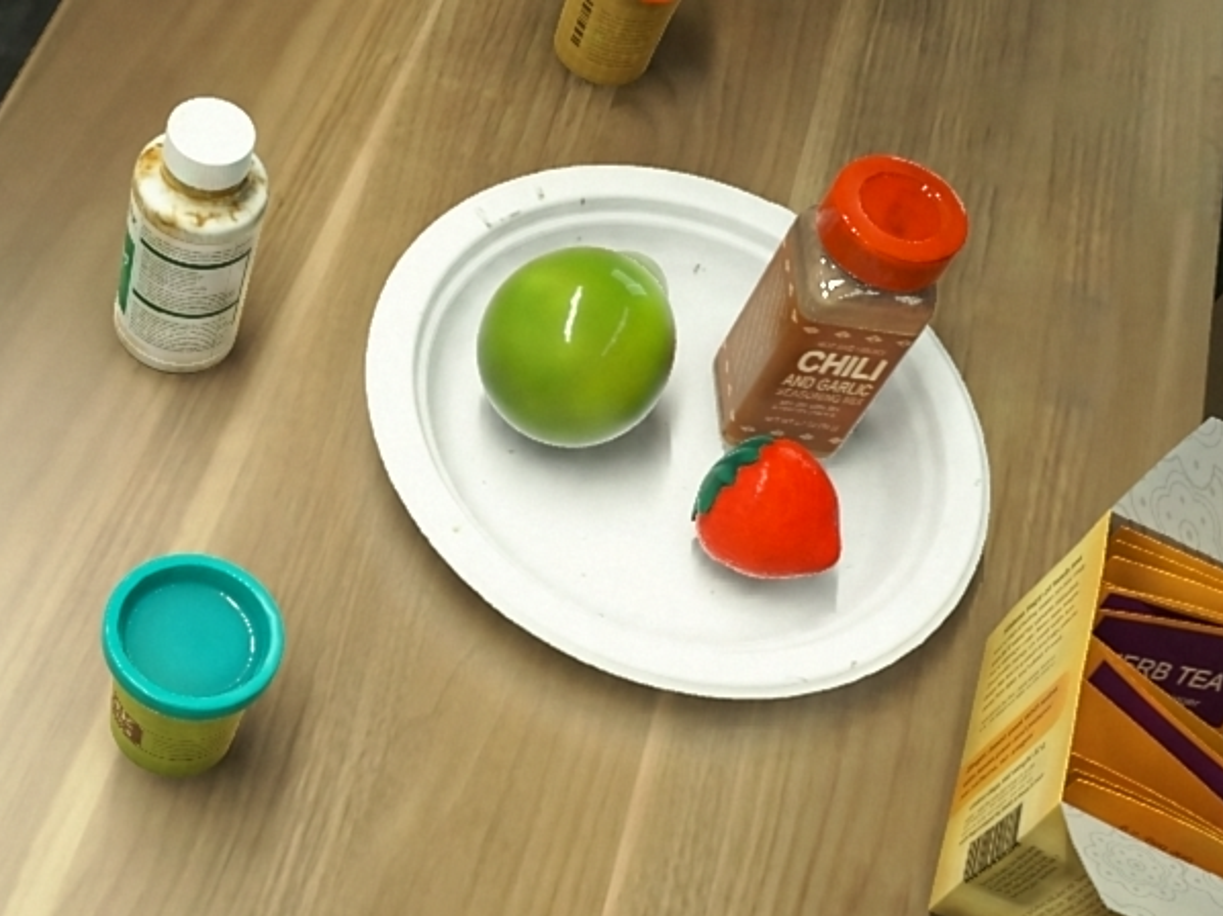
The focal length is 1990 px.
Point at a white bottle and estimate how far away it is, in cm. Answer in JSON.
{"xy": [154, 313], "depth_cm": 63.6}
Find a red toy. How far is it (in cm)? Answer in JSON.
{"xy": [786, 530], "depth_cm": 62.9}
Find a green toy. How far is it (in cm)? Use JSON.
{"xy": [590, 373], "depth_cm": 62.1}
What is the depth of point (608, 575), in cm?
65.1
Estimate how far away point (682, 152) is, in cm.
75.9
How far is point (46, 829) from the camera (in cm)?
57.3
